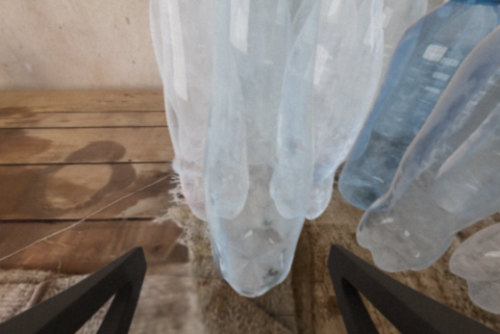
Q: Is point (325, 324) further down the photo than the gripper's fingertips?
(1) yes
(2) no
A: 1
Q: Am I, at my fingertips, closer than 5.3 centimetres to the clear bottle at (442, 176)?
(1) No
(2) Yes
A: 1
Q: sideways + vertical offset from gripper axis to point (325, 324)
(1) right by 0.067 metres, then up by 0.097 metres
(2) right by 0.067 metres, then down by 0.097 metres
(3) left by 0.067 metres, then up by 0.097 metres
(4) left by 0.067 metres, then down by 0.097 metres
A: 2
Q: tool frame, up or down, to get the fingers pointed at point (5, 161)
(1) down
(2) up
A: 1
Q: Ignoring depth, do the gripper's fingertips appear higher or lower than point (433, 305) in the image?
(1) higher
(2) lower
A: 1
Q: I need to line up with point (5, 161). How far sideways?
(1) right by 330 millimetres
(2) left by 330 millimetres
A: 2
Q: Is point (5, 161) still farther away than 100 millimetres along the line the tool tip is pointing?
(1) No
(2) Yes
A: 2
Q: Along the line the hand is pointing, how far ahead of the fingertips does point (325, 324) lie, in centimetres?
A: 2.2 centimetres
